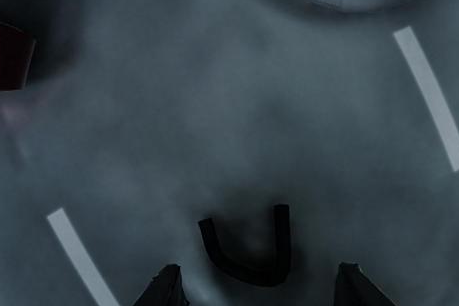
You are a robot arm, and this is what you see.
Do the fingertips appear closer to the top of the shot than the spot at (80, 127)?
no
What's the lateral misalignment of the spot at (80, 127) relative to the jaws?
0.06 m to the left
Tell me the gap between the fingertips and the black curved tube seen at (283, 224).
0.02 m
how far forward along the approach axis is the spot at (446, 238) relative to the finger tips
0.02 m
